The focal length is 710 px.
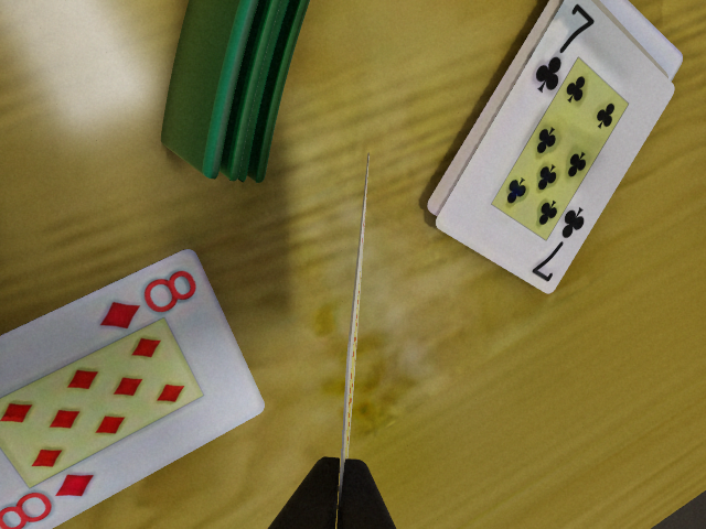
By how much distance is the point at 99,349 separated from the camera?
201mm

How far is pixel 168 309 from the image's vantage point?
20.6 centimetres

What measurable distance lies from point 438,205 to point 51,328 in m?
0.121

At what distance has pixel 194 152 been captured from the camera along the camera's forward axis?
0.164 metres

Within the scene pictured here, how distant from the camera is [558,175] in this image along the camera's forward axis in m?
0.245

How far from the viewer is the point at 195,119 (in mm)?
165

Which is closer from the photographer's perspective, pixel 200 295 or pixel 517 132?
pixel 200 295

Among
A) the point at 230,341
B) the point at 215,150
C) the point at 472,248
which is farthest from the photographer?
the point at 472,248

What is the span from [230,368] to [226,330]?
13mm

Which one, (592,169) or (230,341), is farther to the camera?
(592,169)

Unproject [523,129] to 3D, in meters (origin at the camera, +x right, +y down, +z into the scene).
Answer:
(0.055, -0.044, 0.232)

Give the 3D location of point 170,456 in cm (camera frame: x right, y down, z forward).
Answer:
(-5.7, 6.0, 22.2)

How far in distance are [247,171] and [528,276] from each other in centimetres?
11.4

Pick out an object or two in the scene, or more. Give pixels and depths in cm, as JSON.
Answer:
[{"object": "green curved card rack", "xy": [228, 61], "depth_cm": 15.2}]

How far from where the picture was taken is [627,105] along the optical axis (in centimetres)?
24.7

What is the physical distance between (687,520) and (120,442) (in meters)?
1.916

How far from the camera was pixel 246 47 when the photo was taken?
0.159m

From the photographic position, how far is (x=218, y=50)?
0.157 meters
